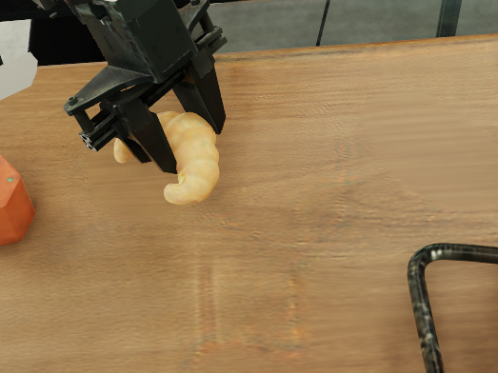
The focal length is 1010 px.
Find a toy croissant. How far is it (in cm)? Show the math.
Pixel: (185, 127)
Edge pixels: (186, 112), (193, 203)
Size in pixels = sqrt((193 - 186)^2 + (203 - 112)^2) = 91 px
Real size: about 5.3 cm
Depth = focal length * real size / size in pixels = 1010 * 5.3 / 91 = 58.8 cm
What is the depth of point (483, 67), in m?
0.652
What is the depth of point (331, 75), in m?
0.658
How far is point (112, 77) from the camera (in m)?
0.522
